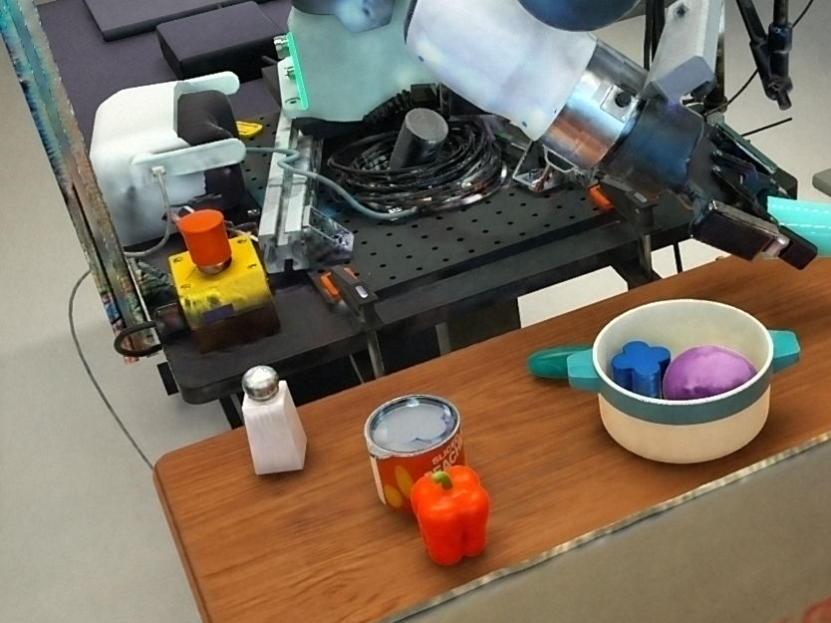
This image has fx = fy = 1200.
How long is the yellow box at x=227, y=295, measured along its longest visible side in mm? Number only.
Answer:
113
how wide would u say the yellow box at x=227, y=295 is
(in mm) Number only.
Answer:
72
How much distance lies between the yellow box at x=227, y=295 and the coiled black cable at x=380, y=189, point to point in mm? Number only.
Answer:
207
